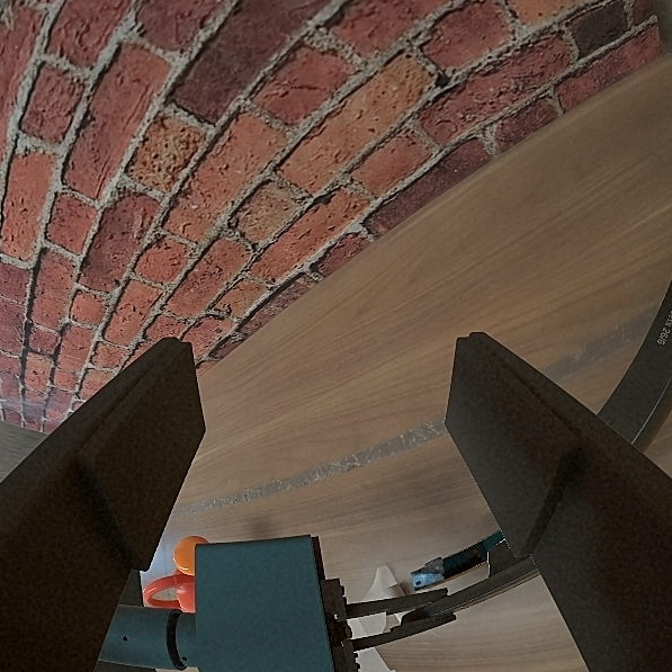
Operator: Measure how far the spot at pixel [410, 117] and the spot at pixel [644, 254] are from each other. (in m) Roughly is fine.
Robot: 0.27
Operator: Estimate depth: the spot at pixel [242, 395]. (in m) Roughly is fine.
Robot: 0.60
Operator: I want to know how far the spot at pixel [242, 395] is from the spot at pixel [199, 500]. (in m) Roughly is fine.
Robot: 0.24
